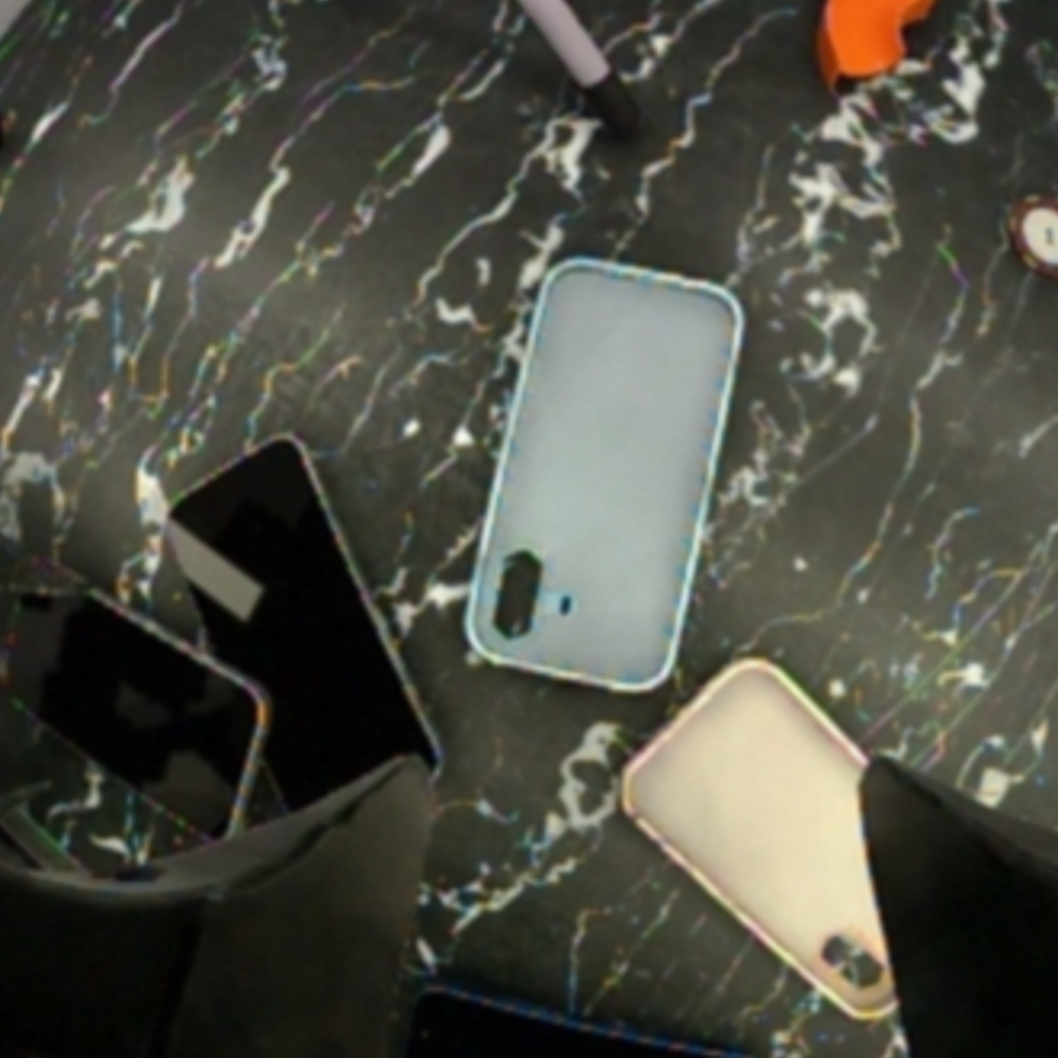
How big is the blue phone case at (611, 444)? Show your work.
Physical size ≈ 15.6 cm
Opposite edges: (561, 676), (649, 269)
Size in the image = √((649 − 561)² + (676 − 269)²) = 416 px
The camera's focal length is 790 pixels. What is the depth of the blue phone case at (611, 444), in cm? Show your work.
Depth = focal length × physical size ÷ size in the image = 790 × 15.6 ÷ 416 = 29.6 cm
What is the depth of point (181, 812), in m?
0.274
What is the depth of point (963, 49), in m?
0.286
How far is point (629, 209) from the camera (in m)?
0.289
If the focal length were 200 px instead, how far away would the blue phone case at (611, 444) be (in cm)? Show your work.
Depth = focal length × physical size ÷ size in the image = 200 × 15.6 ÷ 416 = 7.5 cm
